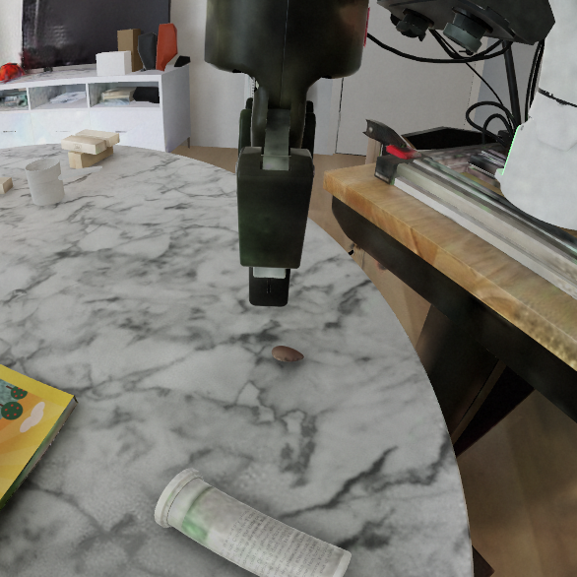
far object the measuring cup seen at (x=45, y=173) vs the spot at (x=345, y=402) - the measuring cup seen at (x=45, y=173)
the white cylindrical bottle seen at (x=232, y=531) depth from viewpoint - 16 cm
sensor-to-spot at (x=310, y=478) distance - 21 cm
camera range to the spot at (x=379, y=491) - 20 cm
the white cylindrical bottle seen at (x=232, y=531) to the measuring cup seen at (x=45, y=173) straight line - 44 cm
